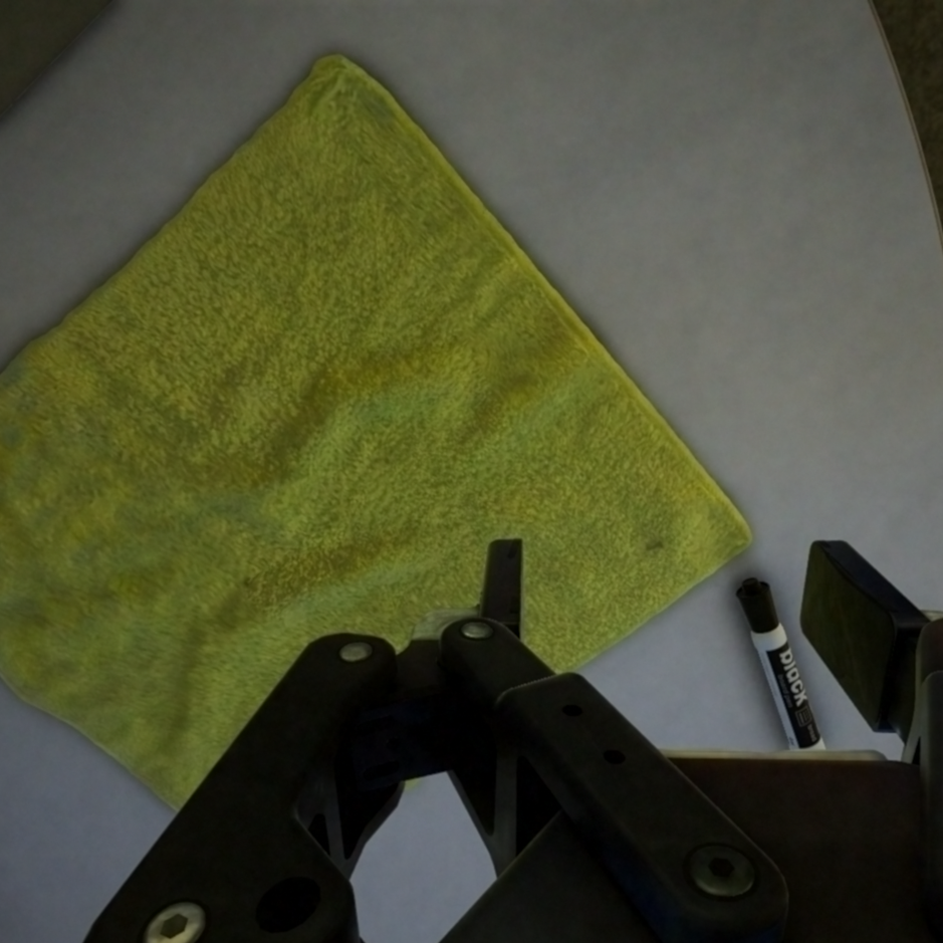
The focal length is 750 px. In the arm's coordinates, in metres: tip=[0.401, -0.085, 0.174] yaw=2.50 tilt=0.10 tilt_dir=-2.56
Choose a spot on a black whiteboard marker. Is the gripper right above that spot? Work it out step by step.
Black whiteboard marker: pixel (780, 688)
Going straight down, the gripper lands at: (565, 426)
Gap right in the picture: about 0.119 m
Gap up in the picture: about -0.142 m
Picture right, in the arm's axes = (cos(yaw), sin(yaw)) = (cos(2.50), sin(2.50)) = (-0.801, 0.598)
Picture up, in the arm's axes = (-sin(yaw), cos(yaw)) = (-0.598, -0.801)
Move = gap right * picture right + gap up * picture up = 0.119 * (-0.801, 0.598) + (-0.142) * (-0.598, -0.801) = (-0.010, 0.185) m
Target = tip + move = (0.401, -0.085) + (-0.010, 0.185) = (0.391, 0.100) m
Distance to move = sqrt((-0.010)^2 + 0.185^2) = 0.185 m
Lined up (within 0.02 m)? 0.185 >= 0.02, so no
